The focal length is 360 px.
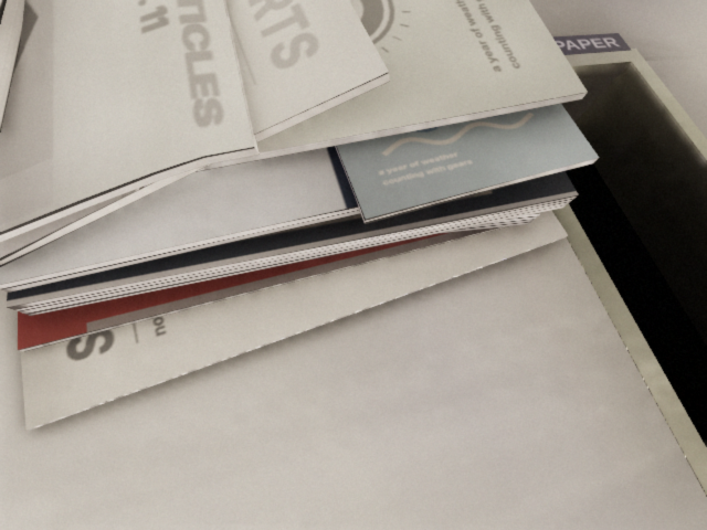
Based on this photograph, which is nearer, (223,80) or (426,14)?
(223,80)

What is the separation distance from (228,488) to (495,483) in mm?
132

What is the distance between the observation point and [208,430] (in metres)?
0.17

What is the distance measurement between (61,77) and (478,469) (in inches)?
10.26

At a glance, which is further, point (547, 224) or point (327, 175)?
point (547, 224)

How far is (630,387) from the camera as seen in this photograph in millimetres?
213

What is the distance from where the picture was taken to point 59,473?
6.23 inches

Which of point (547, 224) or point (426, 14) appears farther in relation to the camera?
point (547, 224)

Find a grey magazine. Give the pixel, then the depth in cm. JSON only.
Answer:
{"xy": [331, 52], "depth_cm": 13.2}

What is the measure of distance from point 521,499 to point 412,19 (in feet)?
0.86

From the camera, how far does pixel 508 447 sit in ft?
0.62

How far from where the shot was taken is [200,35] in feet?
0.46

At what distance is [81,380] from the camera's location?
0.547 feet

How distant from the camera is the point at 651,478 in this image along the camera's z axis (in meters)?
0.19

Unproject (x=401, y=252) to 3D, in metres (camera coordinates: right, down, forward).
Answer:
(0.028, -0.008, 0.210)

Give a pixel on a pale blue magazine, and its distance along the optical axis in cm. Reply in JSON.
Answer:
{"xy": [533, 136], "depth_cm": 18.4}

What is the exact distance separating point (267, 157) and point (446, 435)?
16.8 cm

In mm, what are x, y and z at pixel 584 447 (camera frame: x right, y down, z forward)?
(127, 100, 195)

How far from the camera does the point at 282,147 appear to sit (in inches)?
6.46
